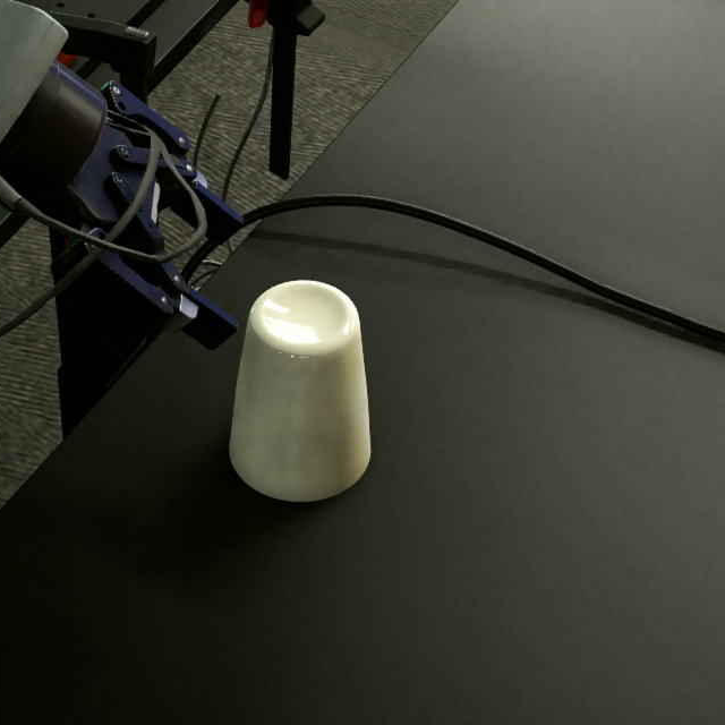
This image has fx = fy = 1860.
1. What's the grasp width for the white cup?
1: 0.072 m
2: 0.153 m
1
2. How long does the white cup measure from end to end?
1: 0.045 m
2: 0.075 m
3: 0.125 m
3
